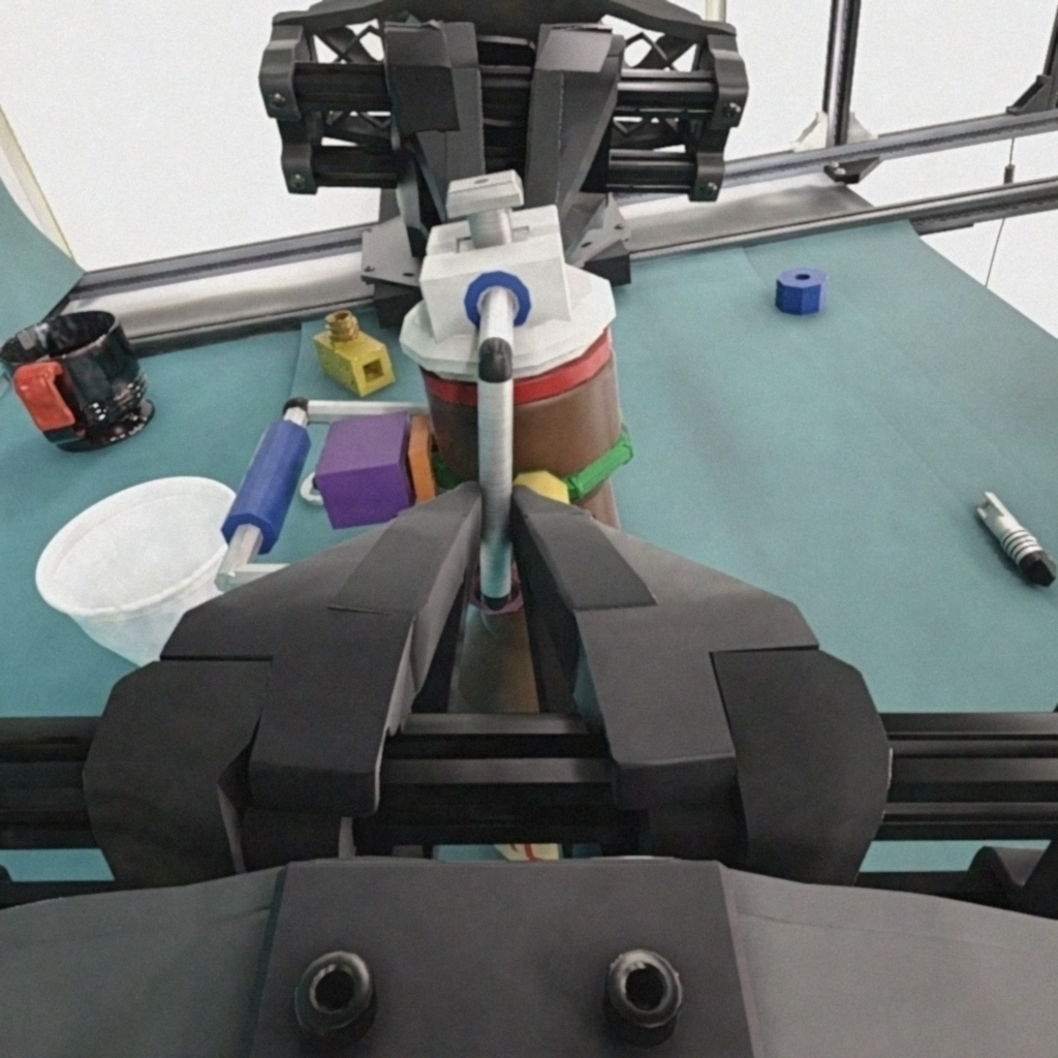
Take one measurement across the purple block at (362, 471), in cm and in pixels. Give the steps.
True span: about 2.1 cm
Edge pixels: (314, 478), (404, 465)
Span in the image = sqrt((404 - 314)^2 + (478 - 465)^2) = 91 px
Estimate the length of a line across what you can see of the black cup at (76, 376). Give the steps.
True span: about 9.7 cm
Edge pixels: (48, 318), (110, 446)
Span in the image = sqrt((110 - 48)^2 + (446 - 318)^2) = 142 px
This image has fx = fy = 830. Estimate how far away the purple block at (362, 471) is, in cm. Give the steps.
Distance from the camera = focal length * true span / span in the image = 830 * 2.1 / 91 = 19.2 cm
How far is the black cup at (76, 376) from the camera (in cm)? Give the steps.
Distance from the camera = focal length * true span / span in the image = 830 * 9.7 / 142 = 56.7 cm
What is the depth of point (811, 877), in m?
0.079
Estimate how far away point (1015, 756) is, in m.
0.092
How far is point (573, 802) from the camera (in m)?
0.086
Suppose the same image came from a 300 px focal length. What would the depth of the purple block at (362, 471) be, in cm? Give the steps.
Distance from the camera = focal length * true span / span in the image = 300 * 2.1 / 91 = 6.9 cm
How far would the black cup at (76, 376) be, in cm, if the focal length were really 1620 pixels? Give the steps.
Distance from the camera = focal length * true span / span in the image = 1620 * 9.7 / 142 = 110.7 cm
